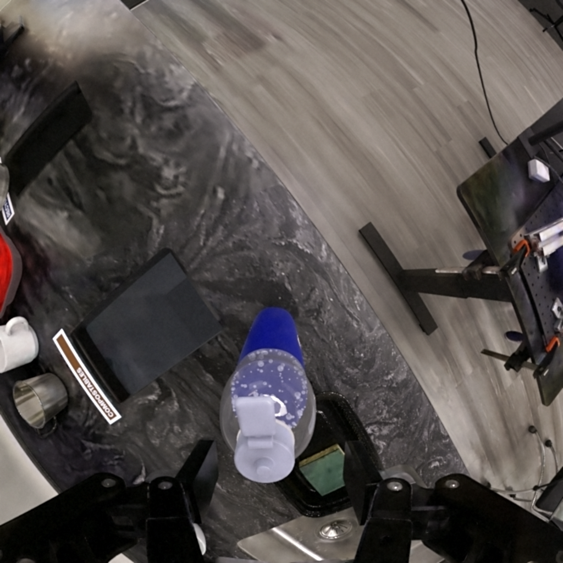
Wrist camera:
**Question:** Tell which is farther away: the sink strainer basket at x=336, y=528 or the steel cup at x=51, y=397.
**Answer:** the sink strainer basket

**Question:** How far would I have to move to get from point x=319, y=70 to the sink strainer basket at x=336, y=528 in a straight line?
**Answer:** 1925 mm

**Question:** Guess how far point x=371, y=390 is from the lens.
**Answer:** 386 mm

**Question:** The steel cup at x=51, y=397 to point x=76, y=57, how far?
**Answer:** 685 mm

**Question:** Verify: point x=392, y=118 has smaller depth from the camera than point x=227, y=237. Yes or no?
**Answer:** no

